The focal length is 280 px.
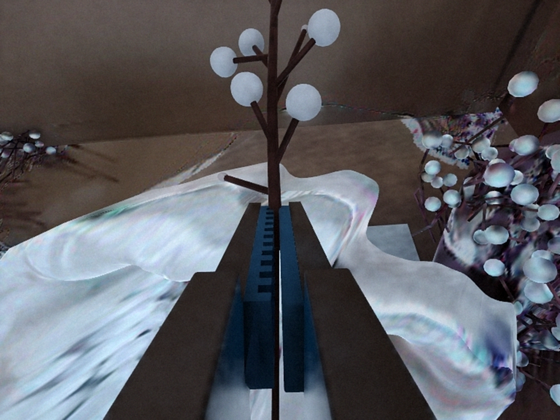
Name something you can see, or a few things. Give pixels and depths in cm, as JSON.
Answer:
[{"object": "dark branch", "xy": [319, 30], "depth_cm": 9.1}]

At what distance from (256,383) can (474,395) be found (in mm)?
146

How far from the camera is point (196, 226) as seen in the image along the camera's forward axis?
15.7 cm

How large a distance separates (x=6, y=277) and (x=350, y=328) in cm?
20.2

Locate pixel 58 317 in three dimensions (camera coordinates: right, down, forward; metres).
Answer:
(-0.131, 0.064, 0.167)

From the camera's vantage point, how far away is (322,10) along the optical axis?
0.090 metres

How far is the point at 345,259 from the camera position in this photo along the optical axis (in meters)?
0.157

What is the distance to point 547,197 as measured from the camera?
213 mm

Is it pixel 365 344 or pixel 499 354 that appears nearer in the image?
pixel 365 344

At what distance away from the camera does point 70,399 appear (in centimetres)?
17.9

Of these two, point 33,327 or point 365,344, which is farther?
point 33,327

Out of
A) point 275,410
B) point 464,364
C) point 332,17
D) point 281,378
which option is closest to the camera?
point 275,410

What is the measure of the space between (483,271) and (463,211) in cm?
5.2

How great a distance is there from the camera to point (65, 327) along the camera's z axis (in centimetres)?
16.7

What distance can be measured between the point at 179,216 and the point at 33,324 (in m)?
0.103

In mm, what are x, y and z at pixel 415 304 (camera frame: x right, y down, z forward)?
(71, 49, 147)

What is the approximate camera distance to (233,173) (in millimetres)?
198

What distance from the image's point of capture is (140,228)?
0.155m
